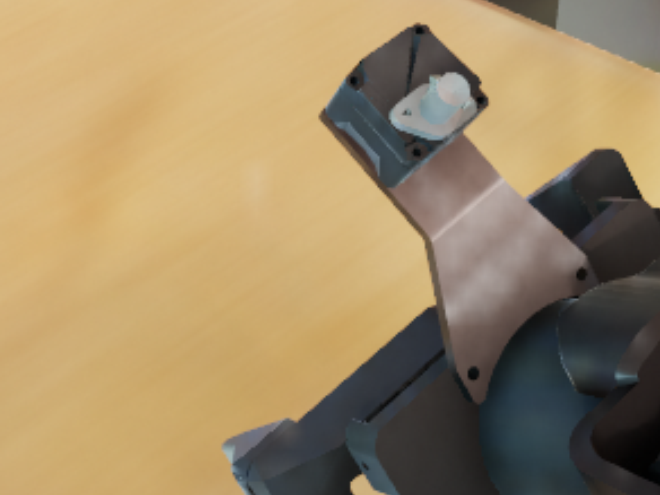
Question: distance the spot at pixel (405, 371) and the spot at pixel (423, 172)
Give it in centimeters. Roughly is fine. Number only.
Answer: 5

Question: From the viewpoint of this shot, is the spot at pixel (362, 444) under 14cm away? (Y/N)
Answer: N

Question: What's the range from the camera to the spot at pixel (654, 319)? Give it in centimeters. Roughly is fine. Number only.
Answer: 27

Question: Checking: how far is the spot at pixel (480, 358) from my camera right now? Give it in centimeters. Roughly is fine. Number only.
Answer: 30

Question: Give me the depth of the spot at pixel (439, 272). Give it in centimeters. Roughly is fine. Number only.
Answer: 30

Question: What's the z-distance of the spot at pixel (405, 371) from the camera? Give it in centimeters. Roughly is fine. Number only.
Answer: 31

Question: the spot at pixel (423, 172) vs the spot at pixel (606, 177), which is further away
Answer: spot at pixel (606, 177)

